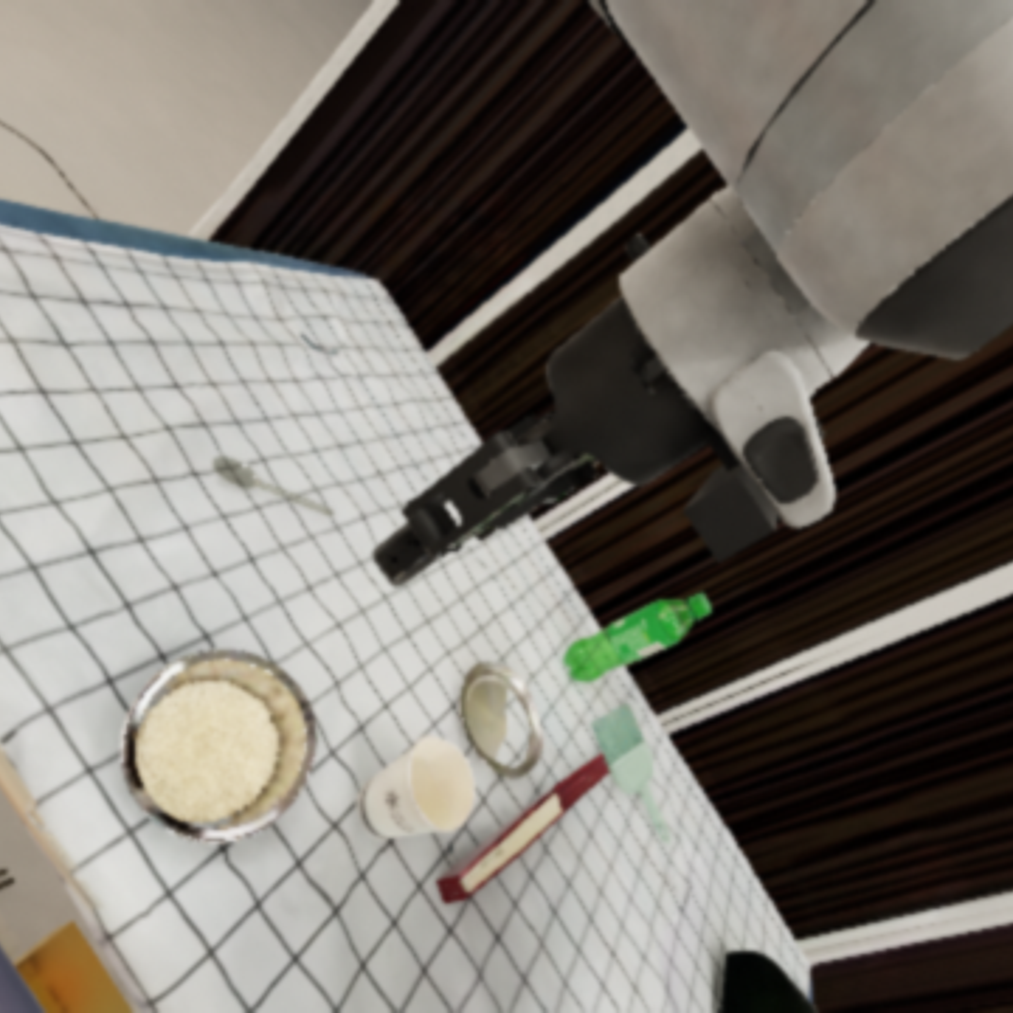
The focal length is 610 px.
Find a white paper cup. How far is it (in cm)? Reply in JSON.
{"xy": [398, 808], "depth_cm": 49.1}
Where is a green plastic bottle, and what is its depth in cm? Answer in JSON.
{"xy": [642, 637], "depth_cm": 81.8}
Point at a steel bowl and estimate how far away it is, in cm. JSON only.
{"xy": [175, 676], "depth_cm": 43.1}
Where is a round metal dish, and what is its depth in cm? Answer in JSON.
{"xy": [485, 696], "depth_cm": 72.2}
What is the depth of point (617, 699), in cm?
95.6
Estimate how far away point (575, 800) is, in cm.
74.1
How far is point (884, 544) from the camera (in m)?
1.087
